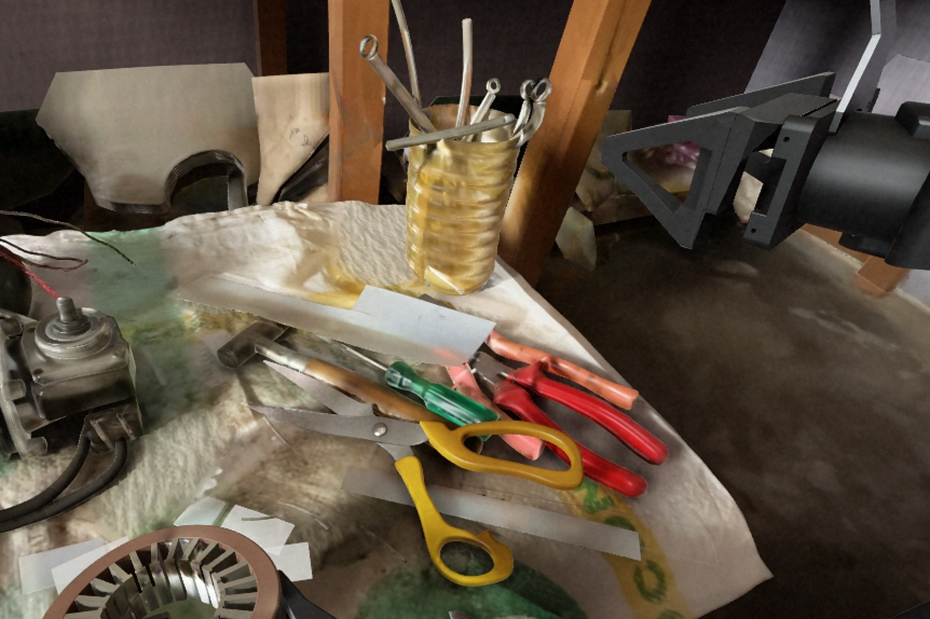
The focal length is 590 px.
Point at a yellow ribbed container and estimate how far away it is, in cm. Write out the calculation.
Pixel: (438, 176)
Endpoints: (456, 296), (464, 141)
Apparent size = √((464 − 456)² + (296 − 141)²) = 155 px
Real size ≈ 13.8 cm
Distance from the camera = focal length × real size / apparent size = 590 × 13.8 / 155 = 52.5 cm
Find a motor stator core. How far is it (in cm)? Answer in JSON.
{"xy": [199, 569], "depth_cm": 25.4}
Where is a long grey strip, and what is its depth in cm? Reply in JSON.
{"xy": [474, 504], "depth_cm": 38.2}
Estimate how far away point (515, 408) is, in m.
0.435
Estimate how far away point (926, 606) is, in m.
0.421
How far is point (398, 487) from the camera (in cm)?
38.6
